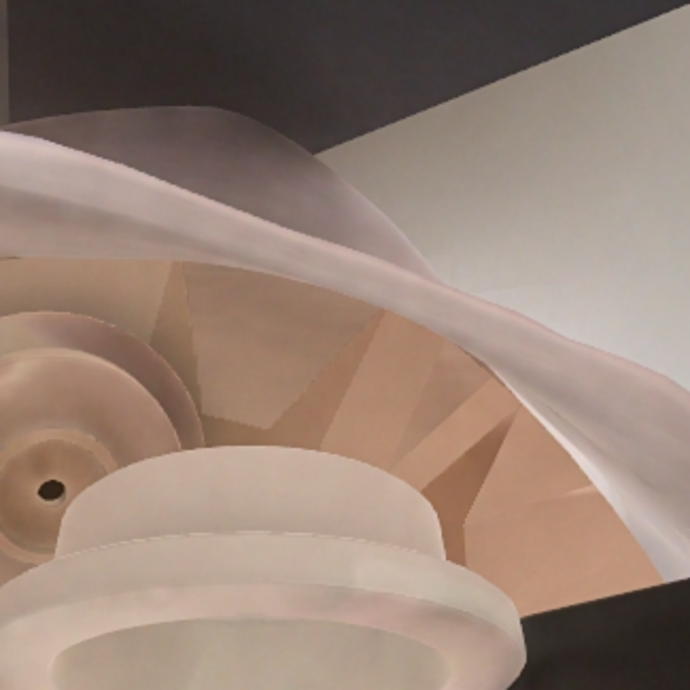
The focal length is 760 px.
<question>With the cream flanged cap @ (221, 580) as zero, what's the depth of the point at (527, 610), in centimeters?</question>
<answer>16.4</answer>
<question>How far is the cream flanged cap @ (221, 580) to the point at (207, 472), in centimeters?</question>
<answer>1.8</answer>
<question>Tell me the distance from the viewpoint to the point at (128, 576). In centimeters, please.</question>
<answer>7.5</answer>
